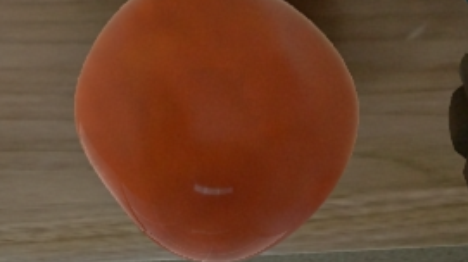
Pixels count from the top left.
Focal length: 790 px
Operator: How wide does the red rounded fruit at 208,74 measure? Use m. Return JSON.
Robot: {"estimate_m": 0.06}
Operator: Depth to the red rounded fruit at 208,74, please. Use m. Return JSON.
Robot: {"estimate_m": 0.14}
